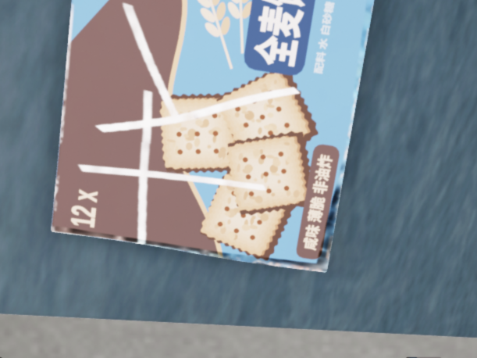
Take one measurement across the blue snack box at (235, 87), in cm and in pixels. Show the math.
True span: about 14.2 cm
Endpoints: (66, 61), (355, 106)
Apparent span = sqrt((355 - 66)^2 + (106 - 61)^2) = 292 px
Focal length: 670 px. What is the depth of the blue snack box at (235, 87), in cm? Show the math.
Depth = focal length * true span / apparent span = 670 * 14.2 / 292 = 32.6 cm
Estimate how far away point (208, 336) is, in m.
1.207
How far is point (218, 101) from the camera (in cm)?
32.9
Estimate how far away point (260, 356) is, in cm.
121.7
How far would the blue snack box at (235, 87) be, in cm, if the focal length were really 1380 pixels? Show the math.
Depth = focal length * true span / apparent span = 1380 * 14.2 / 292 = 67.1 cm
